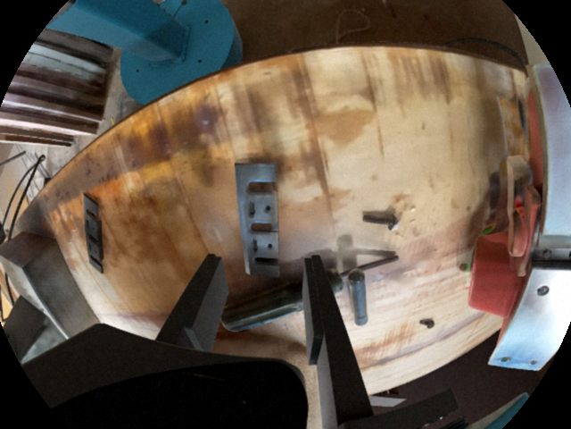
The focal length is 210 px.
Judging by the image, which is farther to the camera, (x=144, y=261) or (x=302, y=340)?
(x=302, y=340)

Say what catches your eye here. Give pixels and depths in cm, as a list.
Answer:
- metal socket wrench (361, 315): 16.1 cm
- grey slotted planer blade (262, 209): 13.2 cm
- dark grey planer blade (93, 245): 14.1 cm

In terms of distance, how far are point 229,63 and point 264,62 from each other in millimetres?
812

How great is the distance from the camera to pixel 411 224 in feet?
0.480

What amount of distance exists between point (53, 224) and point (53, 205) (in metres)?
0.032

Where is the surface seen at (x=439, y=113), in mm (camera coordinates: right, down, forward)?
(112, -73, 111)

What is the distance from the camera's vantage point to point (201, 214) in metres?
0.138

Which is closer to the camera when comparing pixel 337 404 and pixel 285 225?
pixel 337 404

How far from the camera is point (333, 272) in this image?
0.470ft

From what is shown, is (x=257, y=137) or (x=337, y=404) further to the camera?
(x=257, y=137)

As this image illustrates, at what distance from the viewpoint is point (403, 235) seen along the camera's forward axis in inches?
5.90

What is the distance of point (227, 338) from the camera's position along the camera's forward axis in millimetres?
182

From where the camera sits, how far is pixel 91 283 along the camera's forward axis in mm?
170

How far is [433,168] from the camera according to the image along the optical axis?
0.420ft

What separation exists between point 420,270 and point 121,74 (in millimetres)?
1183

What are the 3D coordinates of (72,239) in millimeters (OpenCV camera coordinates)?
(-234, 27, 145)

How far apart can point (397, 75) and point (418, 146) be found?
0.051 meters

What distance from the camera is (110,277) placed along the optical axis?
16.4 centimetres
